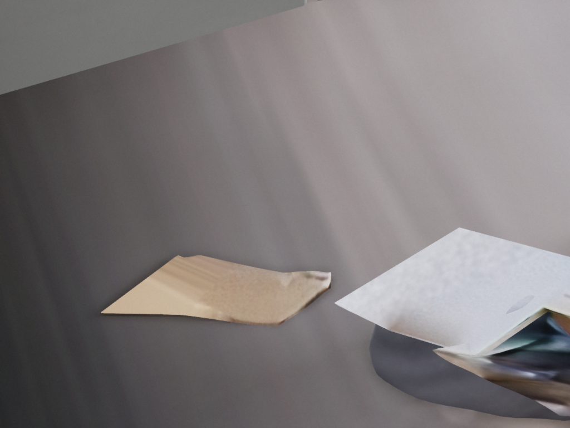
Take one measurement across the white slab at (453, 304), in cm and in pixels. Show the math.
Actual size: about 9.2 cm
Opposite edges: (442, 346), (473, 231)
Apparent size = sqrt((473 - 442)^2 + (346 - 231)^2) = 119 px
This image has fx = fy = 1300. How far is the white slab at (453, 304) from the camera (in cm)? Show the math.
Depth = focal length * actual size / apparent size = 1300 * 9.2 / 119 = 100.5 cm
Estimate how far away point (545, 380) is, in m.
1.007
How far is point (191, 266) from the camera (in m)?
1.209
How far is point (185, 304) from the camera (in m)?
1.185
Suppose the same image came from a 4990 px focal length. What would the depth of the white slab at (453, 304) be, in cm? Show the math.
Depth = focal length * actual size / apparent size = 4990 * 9.2 / 119 = 385.8 cm
